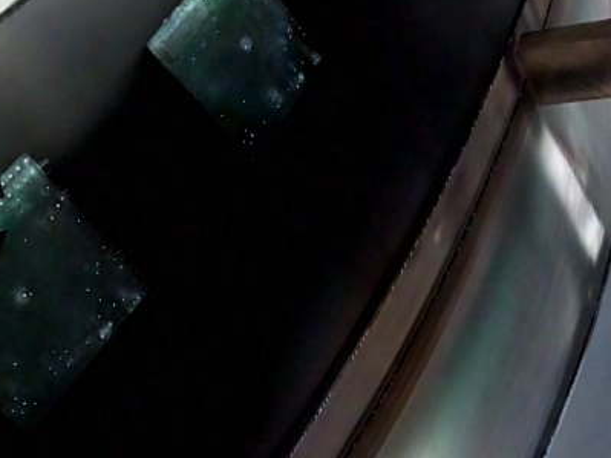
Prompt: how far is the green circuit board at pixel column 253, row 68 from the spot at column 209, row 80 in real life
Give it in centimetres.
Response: About 3.3 cm

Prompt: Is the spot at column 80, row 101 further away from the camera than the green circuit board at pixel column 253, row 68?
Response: No

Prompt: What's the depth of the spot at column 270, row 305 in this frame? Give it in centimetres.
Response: About 36.0 cm

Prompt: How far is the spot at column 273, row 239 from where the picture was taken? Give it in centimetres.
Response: About 36.0 cm

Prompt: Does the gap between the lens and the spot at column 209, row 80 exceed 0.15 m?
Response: Yes

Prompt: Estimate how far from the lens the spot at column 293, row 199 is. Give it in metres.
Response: About 0.371 m

